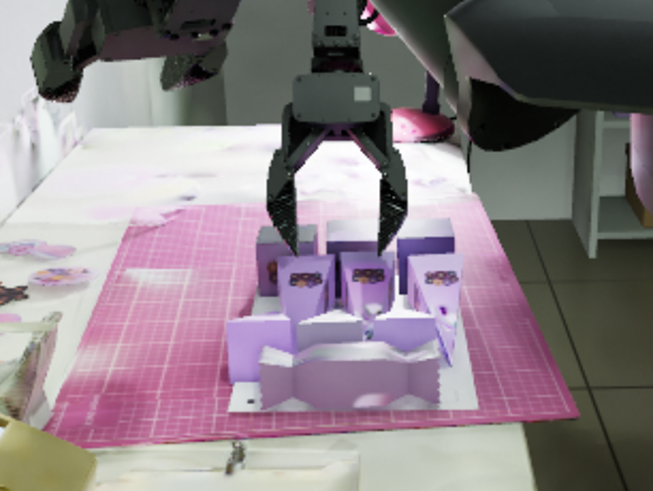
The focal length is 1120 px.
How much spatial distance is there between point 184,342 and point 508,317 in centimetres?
32.2

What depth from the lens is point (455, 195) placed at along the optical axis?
4.841 feet

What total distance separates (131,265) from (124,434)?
0.379m

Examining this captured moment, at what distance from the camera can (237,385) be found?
99.4cm

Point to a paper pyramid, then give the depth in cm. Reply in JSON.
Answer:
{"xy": [444, 287], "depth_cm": 108.8}

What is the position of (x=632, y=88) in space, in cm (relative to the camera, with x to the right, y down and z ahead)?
(10.0, -5.1, 35.8)

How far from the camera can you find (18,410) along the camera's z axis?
35.55 inches

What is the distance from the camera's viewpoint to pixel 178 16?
2.043ft

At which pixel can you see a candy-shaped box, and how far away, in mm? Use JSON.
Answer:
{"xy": [331, 363], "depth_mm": 932}

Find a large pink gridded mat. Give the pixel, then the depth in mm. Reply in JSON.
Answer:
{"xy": [165, 255], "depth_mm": 1313}

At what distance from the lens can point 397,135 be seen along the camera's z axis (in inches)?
67.36

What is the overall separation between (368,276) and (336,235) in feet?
0.246

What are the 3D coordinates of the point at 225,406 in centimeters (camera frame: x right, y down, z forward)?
(-8.7, 13.9, 96.9)

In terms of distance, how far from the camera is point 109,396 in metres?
0.998

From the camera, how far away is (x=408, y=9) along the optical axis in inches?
17.83

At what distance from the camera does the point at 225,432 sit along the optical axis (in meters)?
0.929
